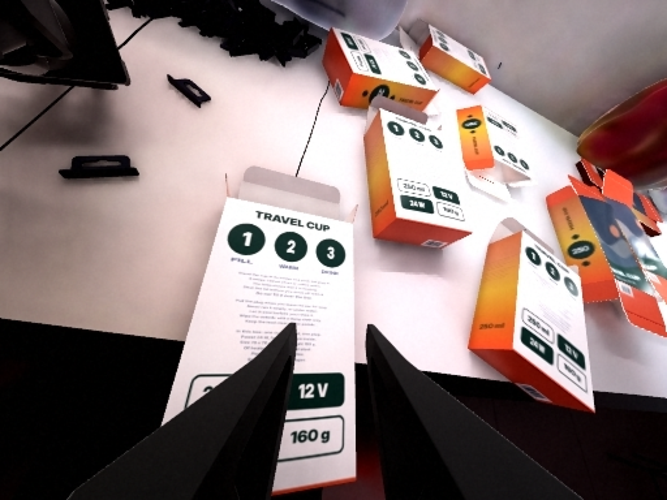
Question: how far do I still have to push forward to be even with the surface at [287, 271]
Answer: Close to 6.9 centimeters.

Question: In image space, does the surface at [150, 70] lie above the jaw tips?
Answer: Yes.

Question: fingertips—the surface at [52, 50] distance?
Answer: Roughly 25.5 centimeters.

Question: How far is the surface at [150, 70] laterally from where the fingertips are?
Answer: Just about 23.0 centimeters to the left.

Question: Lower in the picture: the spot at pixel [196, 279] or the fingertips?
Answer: In the picture, the fingertips appear lower than the spot at pixel [196, 279].

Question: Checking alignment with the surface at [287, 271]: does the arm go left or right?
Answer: Left, as far as I can tell.

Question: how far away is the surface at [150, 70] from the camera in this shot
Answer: It's about 26.4 centimeters away.

